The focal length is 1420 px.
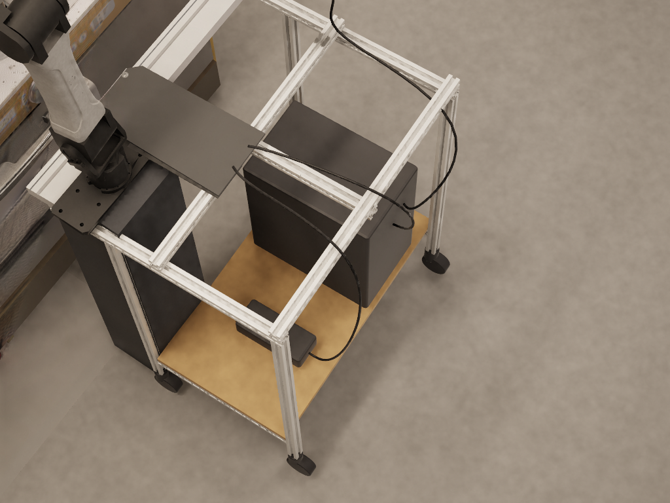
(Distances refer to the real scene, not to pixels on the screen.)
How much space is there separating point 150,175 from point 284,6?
365 millimetres

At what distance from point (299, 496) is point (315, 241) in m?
0.502

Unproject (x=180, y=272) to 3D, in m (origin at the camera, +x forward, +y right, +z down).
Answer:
(2.072, -0.225, 0.031)

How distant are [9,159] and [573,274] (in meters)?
1.113

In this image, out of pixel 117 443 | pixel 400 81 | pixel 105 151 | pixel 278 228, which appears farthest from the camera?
pixel 400 81

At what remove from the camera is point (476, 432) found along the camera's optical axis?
2.658m

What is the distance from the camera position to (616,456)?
2636 millimetres

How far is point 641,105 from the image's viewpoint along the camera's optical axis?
2944 mm

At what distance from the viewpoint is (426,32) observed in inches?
119.07

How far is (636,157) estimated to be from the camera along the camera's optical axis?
2.894 metres

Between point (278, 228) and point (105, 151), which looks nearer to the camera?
point (105, 151)

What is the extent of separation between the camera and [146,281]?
229.3 centimetres

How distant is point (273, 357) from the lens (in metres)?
2.100

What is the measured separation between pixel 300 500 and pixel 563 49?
1.111m

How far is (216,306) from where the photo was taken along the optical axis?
2054mm

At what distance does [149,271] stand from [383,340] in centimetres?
61.6

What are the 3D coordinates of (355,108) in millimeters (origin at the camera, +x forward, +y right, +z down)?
(2950, 43, -298)

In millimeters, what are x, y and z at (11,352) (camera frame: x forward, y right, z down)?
(2737, -625, 194)

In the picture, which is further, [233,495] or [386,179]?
[233,495]

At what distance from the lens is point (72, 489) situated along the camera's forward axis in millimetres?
2624

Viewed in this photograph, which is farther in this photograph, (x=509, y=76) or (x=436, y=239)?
(x=509, y=76)

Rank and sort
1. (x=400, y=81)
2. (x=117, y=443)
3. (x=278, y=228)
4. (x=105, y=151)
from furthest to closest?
(x=400, y=81) > (x=117, y=443) > (x=278, y=228) > (x=105, y=151)

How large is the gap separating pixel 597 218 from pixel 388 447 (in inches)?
25.01
